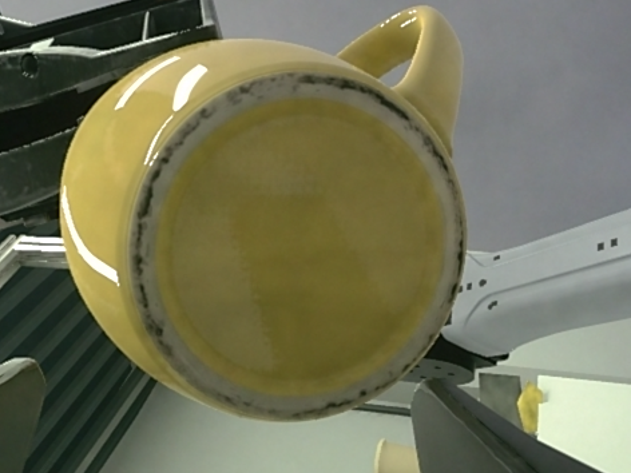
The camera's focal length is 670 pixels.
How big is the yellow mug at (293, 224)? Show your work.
Physical span ≈ 7.0 cm
Endpoints: (68, 263), (462, 196)
Span in pixels = √((462 - 68)² + (263 - 196)²) = 400 px
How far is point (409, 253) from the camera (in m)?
0.111
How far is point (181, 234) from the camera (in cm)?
10.2
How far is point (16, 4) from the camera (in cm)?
84.4
